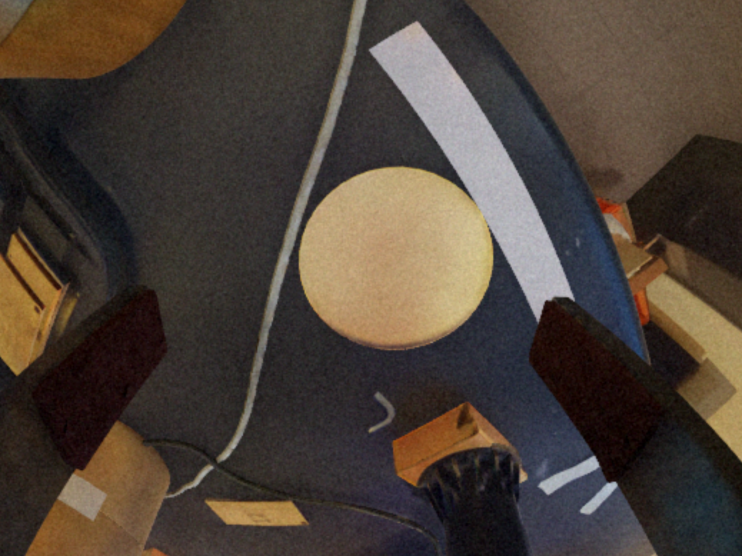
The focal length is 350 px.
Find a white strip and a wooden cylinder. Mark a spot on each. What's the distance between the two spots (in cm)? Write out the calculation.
White strip: pixel (539, 255), depth ≈ 12.4 cm
Wooden cylinder: pixel (399, 282), depth ≈ 12.9 cm
Offset in the image plane ≈ 5.7 cm
Depth offset = 12.9 − 12.4 = 0.5 cm
Straight-line distance = √(offset in the image plane² + depth offset²) = √(5.7² + 0.5²) = 5.7 cm
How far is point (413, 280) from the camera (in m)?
0.129
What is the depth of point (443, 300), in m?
0.133
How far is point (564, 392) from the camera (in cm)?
6.2
